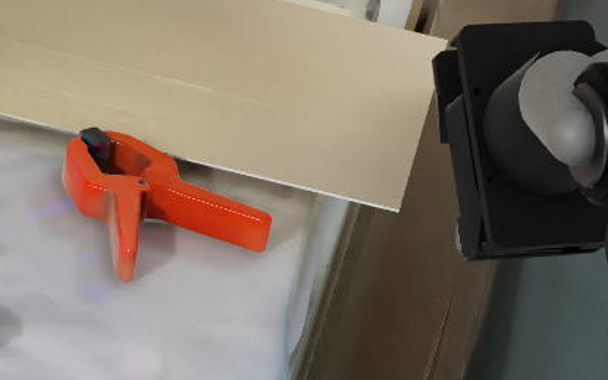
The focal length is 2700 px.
<question>Now determine: the spot at pixel column 589, row 145 or the beige board at column 87, row 46, which is farther from the camera?
(A) the beige board at column 87, row 46
(B) the spot at pixel column 589, row 145</question>
<answer>A</answer>
<question>How far off is the orange spring clamp at column 140, row 163 from whoever took this picture?
(A) 0.81 m
(B) 1.40 m
(C) 2.40 m
(D) 4.14 m</question>
<answer>B</answer>
<question>please estimate depth for the spot at pixel column 50, row 222
(A) 0.63 m
(B) 1.36 m</question>
<answer>B</answer>
<question>More than 0.88 m between the camera and the spot at pixel column 74, row 335?
(A) No
(B) Yes</question>
<answer>B</answer>
<question>I'd like the distance from the camera to the spot at pixel column 598, row 236.
(A) 1.18 m
(B) 2.14 m</question>
<answer>A</answer>
